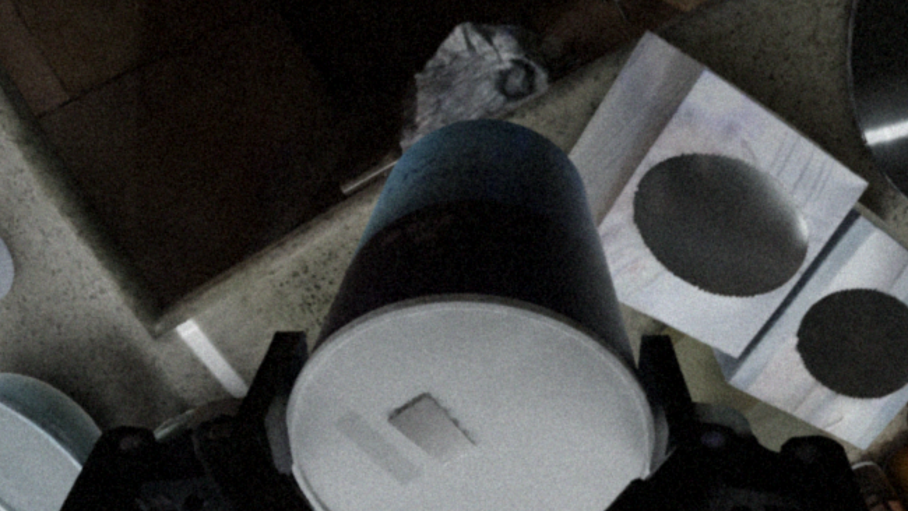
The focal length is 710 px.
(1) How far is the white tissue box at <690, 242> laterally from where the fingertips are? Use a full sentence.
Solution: To line the gripper up with the white tissue box at <690, 242>, it needs to move 9.5 cm to the right.
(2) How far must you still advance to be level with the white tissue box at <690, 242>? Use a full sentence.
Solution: The axial distance from the jaws to the white tissue box at <690, 242> is 13.5 cm.
